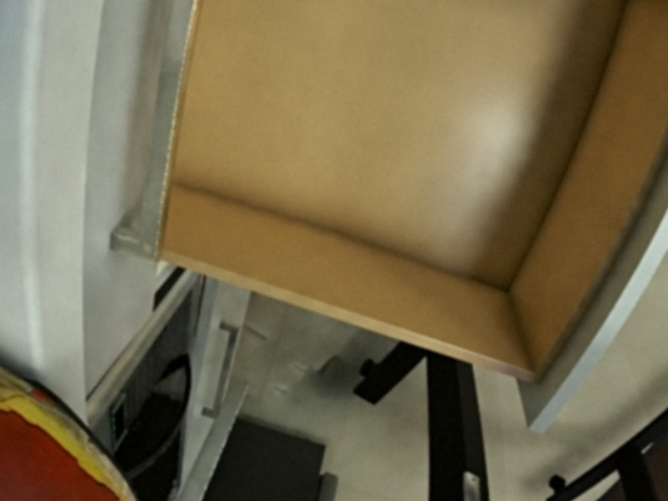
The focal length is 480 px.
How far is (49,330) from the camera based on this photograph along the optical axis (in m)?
0.170

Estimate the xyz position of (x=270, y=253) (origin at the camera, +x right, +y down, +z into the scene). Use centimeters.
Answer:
(-6.1, 0.3, 45.6)

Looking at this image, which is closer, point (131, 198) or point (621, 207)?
point (131, 198)

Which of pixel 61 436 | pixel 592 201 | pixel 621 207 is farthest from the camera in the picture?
pixel 592 201

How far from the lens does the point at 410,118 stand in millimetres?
477

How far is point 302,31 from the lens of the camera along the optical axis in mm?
449

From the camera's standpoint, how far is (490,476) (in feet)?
4.447

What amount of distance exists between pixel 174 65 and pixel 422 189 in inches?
13.38

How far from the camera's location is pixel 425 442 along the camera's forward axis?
1.317 meters

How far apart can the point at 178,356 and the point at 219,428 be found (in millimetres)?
623

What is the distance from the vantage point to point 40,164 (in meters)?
0.135

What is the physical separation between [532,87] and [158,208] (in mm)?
388

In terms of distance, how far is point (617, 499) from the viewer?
1.354m

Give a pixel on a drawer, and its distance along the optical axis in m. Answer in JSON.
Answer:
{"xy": [473, 132], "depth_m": 0.475}

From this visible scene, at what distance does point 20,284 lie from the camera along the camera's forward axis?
149 millimetres

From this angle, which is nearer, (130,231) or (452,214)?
(130,231)

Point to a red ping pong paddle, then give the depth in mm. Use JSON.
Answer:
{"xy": [31, 451], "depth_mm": 175}

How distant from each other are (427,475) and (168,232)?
1.277 meters

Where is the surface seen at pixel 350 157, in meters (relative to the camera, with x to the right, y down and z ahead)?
(0.019, -0.099, 0.502)
